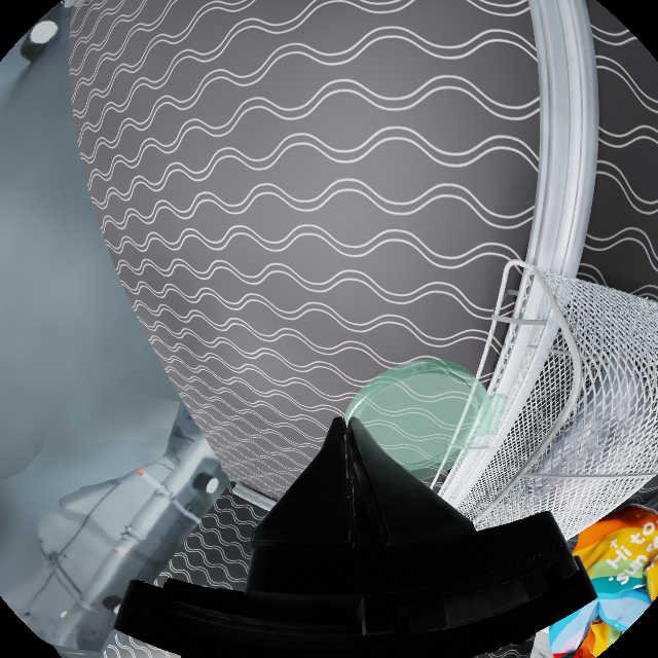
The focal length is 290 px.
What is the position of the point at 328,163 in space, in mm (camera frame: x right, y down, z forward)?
(0, -131, 207)

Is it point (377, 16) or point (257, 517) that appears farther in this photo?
point (257, 517)

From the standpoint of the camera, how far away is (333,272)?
0.878 ft

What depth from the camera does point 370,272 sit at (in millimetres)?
252

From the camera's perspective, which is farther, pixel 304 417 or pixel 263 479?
pixel 263 479

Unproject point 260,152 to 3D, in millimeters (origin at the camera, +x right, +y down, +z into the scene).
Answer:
(-60, -155, 220)

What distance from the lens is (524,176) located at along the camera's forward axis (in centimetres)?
15.2

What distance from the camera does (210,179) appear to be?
0.834 ft

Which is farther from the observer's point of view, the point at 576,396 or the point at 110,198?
the point at 110,198

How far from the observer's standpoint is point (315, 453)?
0.495 meters

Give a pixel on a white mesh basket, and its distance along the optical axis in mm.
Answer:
(576, 381), 76 mm

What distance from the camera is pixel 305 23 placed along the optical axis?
0.440 feet

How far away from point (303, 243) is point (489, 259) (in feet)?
0.533

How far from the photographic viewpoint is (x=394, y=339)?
0.284 metres

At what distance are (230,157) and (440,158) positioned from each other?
18.6cm

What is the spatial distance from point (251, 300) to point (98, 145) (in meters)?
0.347

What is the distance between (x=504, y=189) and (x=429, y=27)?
130 mm

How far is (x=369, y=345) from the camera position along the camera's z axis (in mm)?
302
